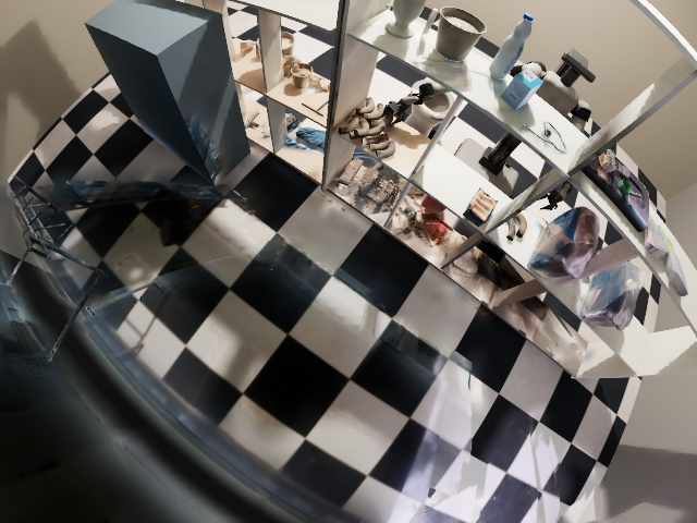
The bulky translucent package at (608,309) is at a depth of 1104 mm.
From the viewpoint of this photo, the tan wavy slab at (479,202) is 1300 mm away.
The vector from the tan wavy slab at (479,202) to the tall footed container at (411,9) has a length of 840 mm.
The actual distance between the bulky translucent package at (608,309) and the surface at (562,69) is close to 1145 mm.
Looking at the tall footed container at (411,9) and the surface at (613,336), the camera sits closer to the tall footed container at (411,9).
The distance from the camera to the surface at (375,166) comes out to 2019 mm.
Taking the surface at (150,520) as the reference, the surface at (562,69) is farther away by 435 mm.
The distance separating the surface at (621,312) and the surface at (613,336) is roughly 387 mm.
